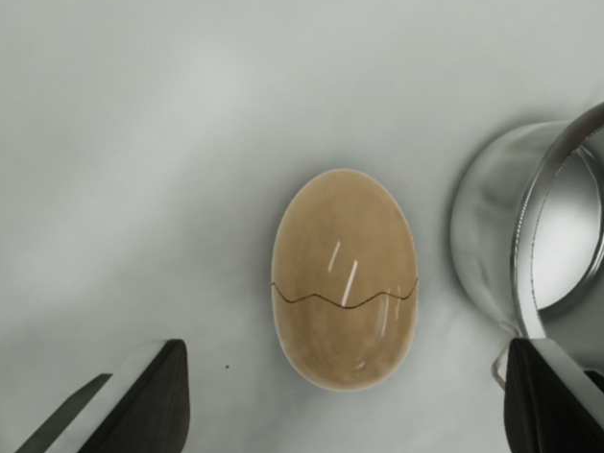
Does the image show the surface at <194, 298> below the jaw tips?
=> No.
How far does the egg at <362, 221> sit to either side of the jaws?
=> 0.005 m right.
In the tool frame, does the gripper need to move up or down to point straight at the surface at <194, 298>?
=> Down.
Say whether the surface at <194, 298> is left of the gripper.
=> Yes.
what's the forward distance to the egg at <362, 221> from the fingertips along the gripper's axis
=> Approximately 0.027 m.
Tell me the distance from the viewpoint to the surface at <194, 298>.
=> Approximately 0.129 m.
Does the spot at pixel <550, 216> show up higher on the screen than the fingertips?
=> Yes.
